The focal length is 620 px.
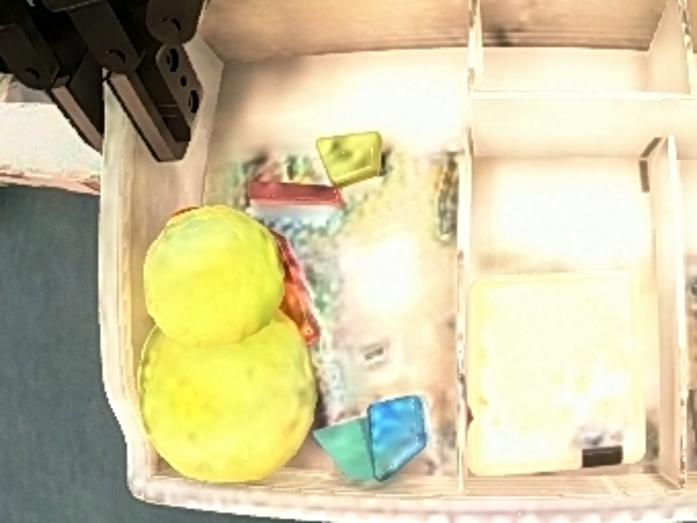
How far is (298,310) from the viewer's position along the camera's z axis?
182 millimetres

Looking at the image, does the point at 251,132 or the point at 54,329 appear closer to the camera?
the point at 251,132

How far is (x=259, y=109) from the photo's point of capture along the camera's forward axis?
20.7 centimetres

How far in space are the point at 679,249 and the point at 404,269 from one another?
7.9 cm

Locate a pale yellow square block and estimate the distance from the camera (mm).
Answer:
[536,411], 149 mm

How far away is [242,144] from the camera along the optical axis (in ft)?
0.675

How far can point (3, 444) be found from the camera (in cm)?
44.1

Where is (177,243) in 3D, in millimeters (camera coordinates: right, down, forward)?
(-41, -5, 144)

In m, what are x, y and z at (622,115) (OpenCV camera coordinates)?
(0.068, -0.038, 0.144)

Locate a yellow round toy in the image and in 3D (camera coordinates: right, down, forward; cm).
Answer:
(212, 392), at (-3.4, 3.1, 14.7)

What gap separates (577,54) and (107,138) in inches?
5.70

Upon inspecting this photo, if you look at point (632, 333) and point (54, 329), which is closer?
point (632, 333)

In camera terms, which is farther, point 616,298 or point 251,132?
point 251,132

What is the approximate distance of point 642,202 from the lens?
170 millimetres

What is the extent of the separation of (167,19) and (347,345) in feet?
0.344

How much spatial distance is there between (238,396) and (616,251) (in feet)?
0.372

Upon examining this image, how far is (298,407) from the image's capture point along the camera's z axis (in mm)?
155

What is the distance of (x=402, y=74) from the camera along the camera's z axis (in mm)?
197

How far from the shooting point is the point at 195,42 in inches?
7.55
